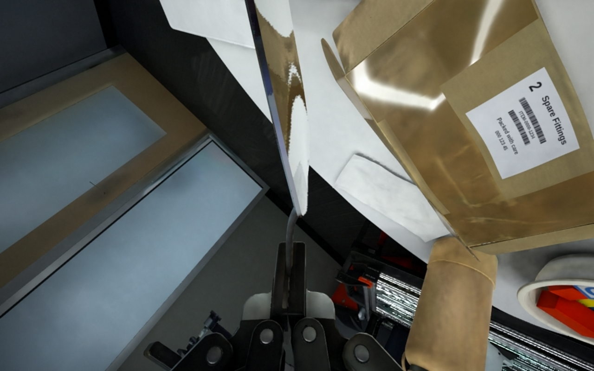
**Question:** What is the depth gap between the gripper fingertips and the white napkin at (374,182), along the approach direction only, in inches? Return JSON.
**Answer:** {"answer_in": 9.4}

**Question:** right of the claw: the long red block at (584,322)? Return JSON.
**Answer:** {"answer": true}

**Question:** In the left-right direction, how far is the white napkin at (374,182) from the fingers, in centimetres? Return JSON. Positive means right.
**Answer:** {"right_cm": 14.0}

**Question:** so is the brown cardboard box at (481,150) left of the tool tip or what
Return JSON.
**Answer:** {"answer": false}

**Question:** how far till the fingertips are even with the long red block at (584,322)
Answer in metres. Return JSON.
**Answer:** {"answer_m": 0.039}

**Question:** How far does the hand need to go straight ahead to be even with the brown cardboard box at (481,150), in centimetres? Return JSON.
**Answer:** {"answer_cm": 10.5}

